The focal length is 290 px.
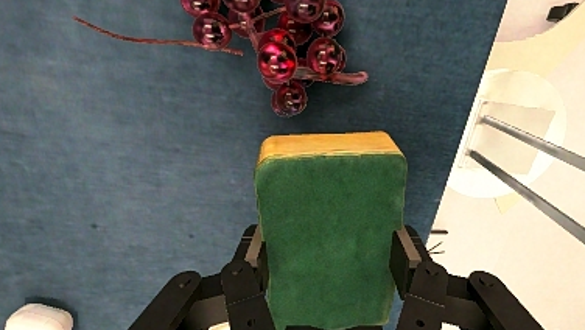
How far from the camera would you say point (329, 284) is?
0.15m

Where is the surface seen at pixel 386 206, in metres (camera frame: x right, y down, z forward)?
(0.044, 0.019, 0.129)

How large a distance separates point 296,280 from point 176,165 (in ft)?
0.39

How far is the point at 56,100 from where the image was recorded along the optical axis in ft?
0.66

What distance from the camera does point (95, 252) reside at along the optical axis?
247 millimetres

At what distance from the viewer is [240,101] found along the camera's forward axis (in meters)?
0.19

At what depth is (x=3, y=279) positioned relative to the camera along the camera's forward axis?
26.7 cm

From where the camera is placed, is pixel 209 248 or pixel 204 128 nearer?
pixel 204 128

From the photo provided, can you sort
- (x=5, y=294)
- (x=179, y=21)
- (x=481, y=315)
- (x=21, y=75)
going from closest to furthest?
1. (x=481, y=315)
2. (x=179, y=21)
3. (x=21, y=75)
4. (x=5, y=294)

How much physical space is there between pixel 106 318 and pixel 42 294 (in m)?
0.05

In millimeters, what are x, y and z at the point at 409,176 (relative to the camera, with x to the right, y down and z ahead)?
(83, 8, 194)

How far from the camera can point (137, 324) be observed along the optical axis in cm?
9.9

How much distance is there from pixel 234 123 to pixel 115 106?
75 mm

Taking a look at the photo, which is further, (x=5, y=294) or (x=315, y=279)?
(x=5, y=294)

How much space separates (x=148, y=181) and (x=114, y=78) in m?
0.07

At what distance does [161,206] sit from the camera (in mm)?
224

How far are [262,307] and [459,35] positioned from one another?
17.3 cm

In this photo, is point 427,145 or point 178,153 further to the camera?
point 178,153

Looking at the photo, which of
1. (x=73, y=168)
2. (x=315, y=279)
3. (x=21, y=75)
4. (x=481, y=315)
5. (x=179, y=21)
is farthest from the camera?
(x=73, y=168)

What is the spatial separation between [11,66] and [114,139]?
0.07 m

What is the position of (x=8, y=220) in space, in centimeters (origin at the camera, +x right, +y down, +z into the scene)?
(-20.7, 4.1, 24.2)

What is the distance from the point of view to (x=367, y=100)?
0.18 meters

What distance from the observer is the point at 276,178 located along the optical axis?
0.12 meters
